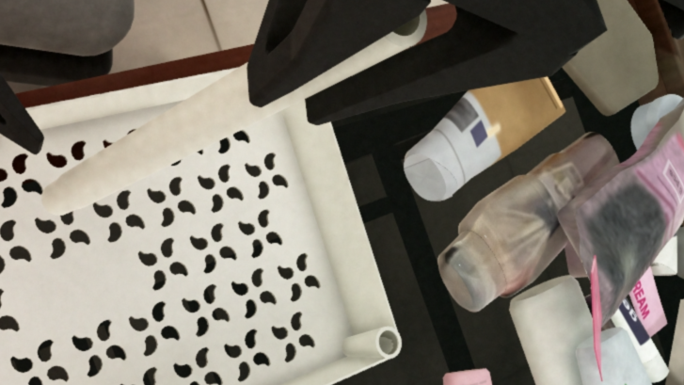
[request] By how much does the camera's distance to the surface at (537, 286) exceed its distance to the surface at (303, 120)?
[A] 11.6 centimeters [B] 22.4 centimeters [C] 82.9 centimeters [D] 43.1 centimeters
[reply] A
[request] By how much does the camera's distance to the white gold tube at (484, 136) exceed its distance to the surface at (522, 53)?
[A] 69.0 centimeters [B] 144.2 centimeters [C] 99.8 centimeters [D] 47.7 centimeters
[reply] D
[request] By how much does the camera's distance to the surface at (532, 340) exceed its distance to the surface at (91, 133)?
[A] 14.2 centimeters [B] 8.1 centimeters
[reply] A
